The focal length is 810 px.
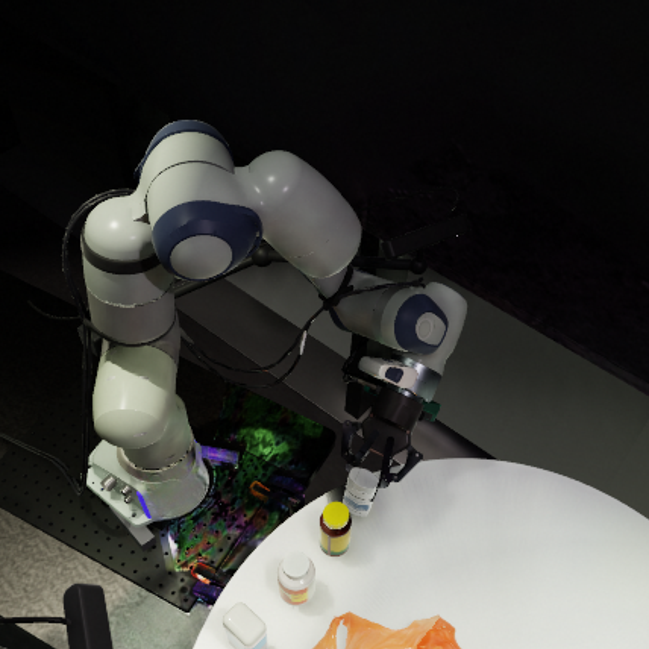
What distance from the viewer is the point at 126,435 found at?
44.10 inches

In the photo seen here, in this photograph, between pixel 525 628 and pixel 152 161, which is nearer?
pixel 152 161

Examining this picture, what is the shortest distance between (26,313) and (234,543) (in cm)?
71.1

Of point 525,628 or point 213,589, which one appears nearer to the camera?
point 525,628

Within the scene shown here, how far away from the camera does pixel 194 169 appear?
0.947m

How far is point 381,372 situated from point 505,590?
15.82 inches

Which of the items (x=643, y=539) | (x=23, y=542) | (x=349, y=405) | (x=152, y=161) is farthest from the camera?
(x=349, y=405)

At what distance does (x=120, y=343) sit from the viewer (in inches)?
42.99

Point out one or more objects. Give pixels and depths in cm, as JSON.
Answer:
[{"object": "white bottle", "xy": [300, 595], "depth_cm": 121.3}]

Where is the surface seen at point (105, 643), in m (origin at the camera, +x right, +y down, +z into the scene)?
(-0.220, 0.322, 0.833)

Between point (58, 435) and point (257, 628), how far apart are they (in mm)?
620

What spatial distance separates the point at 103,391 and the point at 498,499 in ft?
2.202

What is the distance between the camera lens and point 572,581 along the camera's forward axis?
1.273m

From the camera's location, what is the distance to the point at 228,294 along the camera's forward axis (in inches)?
120.05

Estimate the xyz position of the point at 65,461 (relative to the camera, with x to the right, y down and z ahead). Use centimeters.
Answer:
(-47.1, 25.1, 151.7)

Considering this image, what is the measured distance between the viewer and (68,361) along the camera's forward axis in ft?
5.535

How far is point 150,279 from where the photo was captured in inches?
40.09

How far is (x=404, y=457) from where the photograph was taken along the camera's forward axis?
2.614 meters
